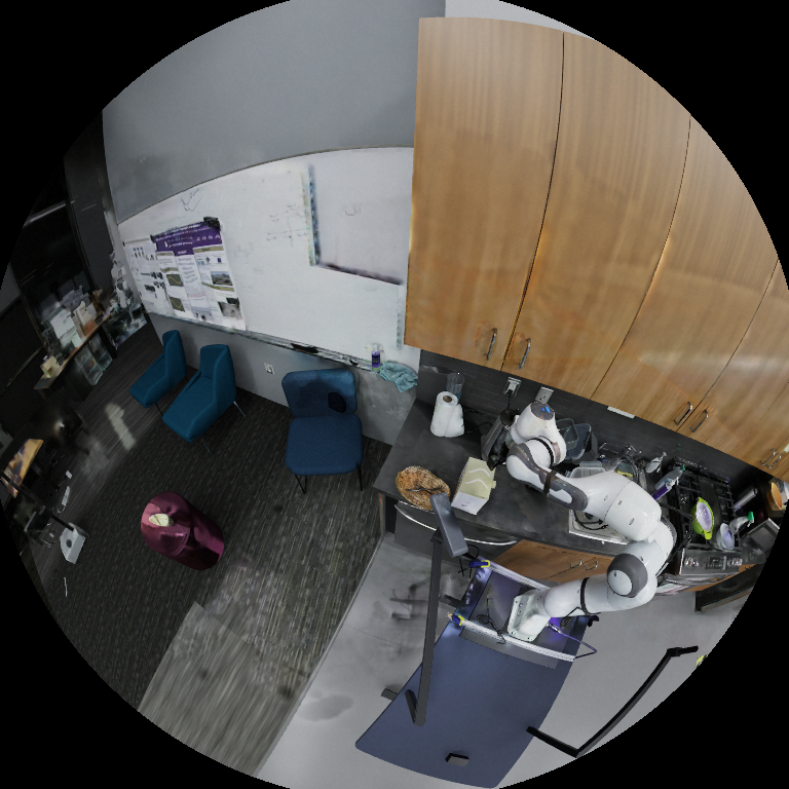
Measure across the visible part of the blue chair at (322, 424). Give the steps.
True size ≈ 64.2 cm
Edge pixels: (319, 369), (325, 474)
Size in the image = sqrt((325 - 319)^2 + (474 - 369)^2) = 105 px
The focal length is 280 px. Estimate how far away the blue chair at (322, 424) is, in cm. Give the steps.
Distance = focal length * true size / size in the image = 280 * 64.2 / 105 = 171.2 cm
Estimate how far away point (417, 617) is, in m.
1.358
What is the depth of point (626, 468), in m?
1.116
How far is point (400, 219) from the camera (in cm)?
106.5
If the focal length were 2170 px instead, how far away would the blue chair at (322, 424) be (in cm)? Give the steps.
Distance = focal length * true size / size in the image = 2170 * 64.2 / 105 = 1326.8 cm
